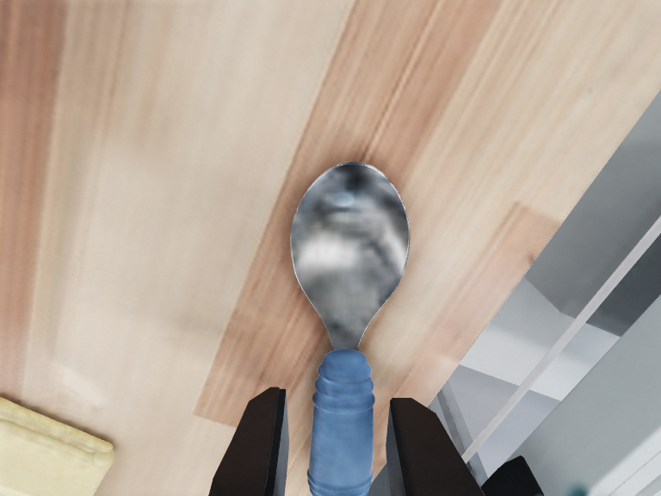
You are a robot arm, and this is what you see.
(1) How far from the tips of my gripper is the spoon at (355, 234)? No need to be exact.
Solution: 6 cm from the fingertips.
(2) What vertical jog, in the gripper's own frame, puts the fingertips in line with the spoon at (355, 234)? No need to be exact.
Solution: Move 6 cm up.
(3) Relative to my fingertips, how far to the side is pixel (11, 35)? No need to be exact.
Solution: Should be 8 cm left.
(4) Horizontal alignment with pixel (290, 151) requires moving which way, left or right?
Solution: Hmm, left.
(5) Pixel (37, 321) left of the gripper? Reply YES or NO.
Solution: YES
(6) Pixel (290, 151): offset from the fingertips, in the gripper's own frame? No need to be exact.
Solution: It's 1 cm left, 8 cm up and 1 cm forward in the gripper's frame.
